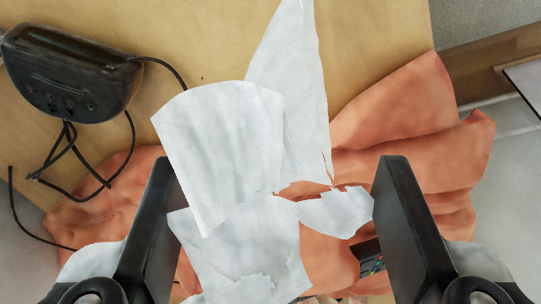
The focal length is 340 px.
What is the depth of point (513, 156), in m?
1.004
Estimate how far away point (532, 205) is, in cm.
87.8
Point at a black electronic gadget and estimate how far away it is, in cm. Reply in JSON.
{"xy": [35, 68], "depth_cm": 26.0}
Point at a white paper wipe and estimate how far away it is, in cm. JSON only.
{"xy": [228, 122], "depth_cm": 8.1}
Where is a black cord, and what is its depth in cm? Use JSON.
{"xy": [65, 124], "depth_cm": 32.4}
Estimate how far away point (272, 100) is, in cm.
8.6
